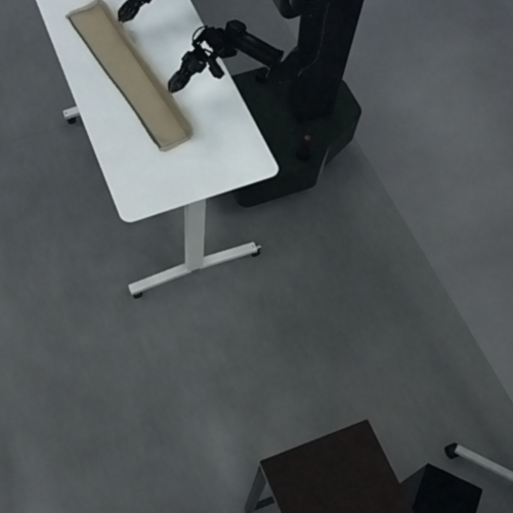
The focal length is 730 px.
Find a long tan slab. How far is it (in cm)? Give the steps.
Position in the image: (159, 101)
Opposite edges: (115, 85), (148, 62)
Span in pixels = √((148 − 115)² + (85 − 62)²) = 40 px
True span ≈ 15.7 cm
Depth = focal length × true span ÷ span in pixels = 730 × 15.7 ÷ 40 = 286.5 cm
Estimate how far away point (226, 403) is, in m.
3.031
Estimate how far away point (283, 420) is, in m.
3.007
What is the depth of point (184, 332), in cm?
317.7
